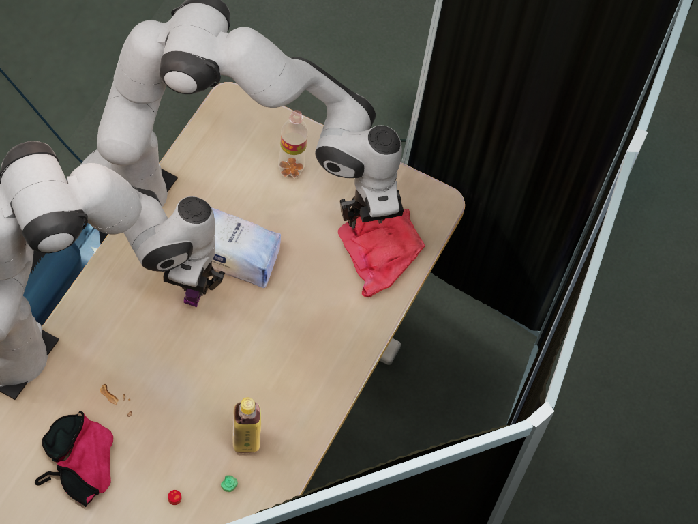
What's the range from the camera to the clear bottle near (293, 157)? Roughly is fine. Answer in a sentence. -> The clear bottle near (293, 157) sits 3.6 metres from the camera.
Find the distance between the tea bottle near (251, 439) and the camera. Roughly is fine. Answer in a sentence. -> Relative to the camera, the tea bottle near (251, 439) sits at a depth of 3.3 metres.
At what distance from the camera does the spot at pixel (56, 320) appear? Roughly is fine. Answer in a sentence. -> The spot at pixel (56, 320) is at a depth of 3.5 metres.
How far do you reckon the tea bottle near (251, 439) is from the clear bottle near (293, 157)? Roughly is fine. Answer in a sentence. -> In the real scene, the tea bottle near (251, 439) and the clear bottle near (293, 157) are separated by 0.7 metres, point to point.
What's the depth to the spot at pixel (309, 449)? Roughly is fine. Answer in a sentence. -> The z-distance from the camera to the spot at pixel (309, 449) is 3.4 metres.
